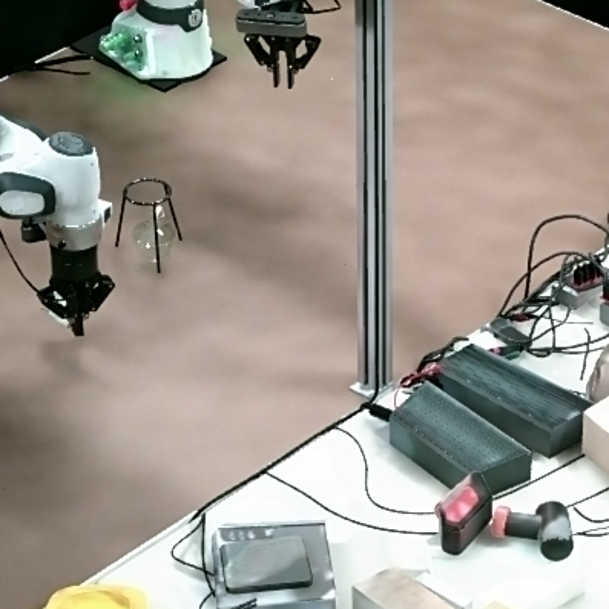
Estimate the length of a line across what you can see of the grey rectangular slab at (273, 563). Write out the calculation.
Real size ≈ 12.6 cm
Endpoints: (222, 570), (308, 560)
Apparent size = sqrt((308 - 222)^2 + (570 - 560)^2) = 87 px
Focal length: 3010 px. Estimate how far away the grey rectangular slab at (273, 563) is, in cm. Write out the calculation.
Distance = focal length * real size / apparent size = 3010 * 12.6 / 87 = 435.9 cm
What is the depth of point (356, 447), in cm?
474.3
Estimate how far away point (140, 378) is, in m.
4.88
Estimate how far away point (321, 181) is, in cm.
537.4
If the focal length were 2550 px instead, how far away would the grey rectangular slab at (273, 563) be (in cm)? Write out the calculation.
Distance = focal length * real size / apparent size = 2550 * 12.6 / 87 = 369.3 cm
